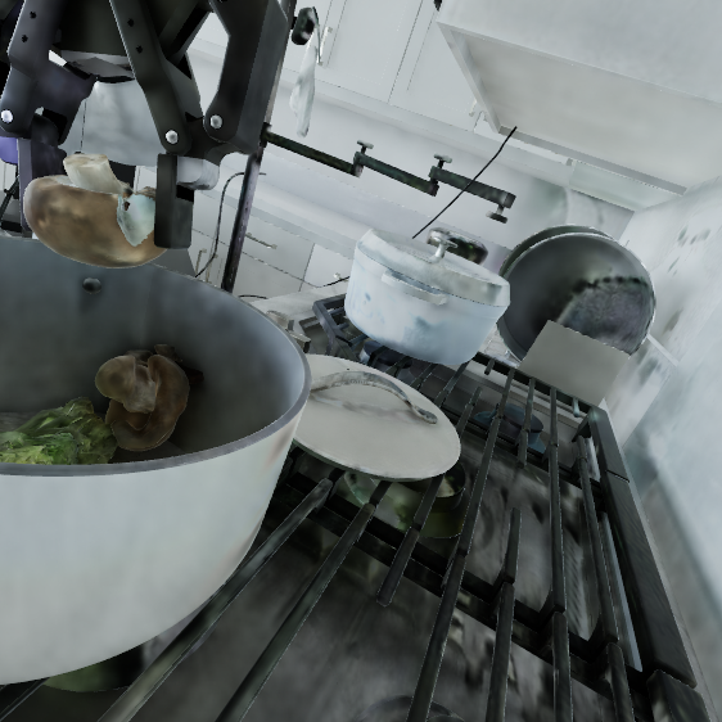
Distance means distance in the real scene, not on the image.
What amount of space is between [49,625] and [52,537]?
0.122ft

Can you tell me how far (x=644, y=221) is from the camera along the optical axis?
169.8cm

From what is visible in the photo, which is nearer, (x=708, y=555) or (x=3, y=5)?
(x=3, y=5)

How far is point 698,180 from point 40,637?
149.8 cm

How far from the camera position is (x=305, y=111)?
3.652 ft

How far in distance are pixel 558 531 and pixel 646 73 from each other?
632 millimetres

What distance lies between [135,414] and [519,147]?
1.941m

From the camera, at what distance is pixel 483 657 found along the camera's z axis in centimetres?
32.9

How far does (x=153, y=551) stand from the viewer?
151 mm

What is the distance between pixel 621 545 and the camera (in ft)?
1.355

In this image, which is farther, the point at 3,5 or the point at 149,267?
the point at 149,267

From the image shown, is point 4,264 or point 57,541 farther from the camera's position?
point 4,264

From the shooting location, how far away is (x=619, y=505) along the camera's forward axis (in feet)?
1.542

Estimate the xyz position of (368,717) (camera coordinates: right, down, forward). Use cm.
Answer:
(0.4, 19.6, 25.9)

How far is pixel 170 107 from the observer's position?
0.600 ft

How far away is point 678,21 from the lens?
0.614 m

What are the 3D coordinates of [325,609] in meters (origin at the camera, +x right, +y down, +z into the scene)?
(-0.024, 0.169, 0.319)
